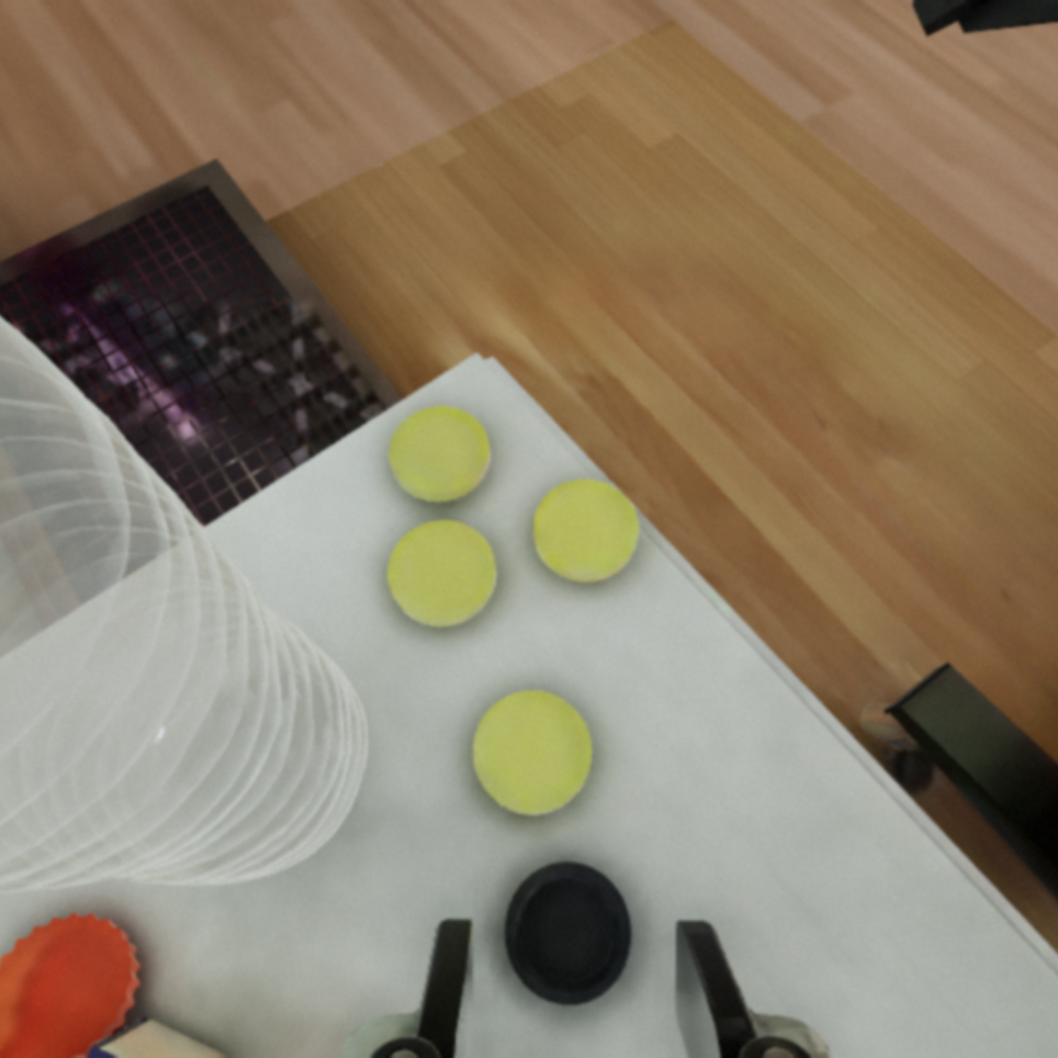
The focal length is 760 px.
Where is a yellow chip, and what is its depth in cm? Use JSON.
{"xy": [537, 759], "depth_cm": 20.4}
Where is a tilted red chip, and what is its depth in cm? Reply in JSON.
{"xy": [54, 983], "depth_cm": 18.0}
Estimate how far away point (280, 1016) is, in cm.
18.7
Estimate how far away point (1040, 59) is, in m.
1.241
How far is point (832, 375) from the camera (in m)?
0.998
